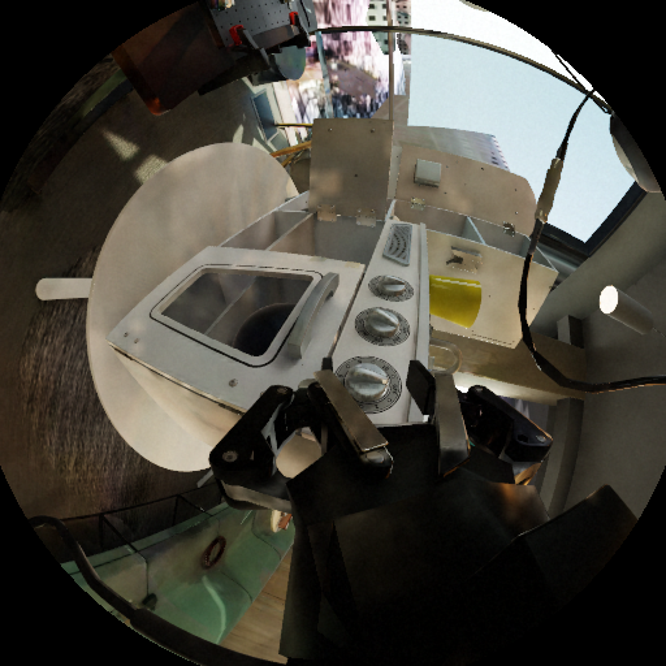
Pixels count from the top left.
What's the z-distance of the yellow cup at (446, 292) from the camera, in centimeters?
Roughly 32.2 cm.
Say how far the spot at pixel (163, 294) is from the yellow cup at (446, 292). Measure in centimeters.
About 40.7 cm.
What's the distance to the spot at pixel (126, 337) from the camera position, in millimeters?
Estimated at 233 mm.
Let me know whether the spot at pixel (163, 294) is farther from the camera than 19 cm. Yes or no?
Yes.
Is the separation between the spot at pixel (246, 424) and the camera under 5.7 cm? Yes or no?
No.
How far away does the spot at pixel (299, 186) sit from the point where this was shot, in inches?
Roughly 62.3 in.
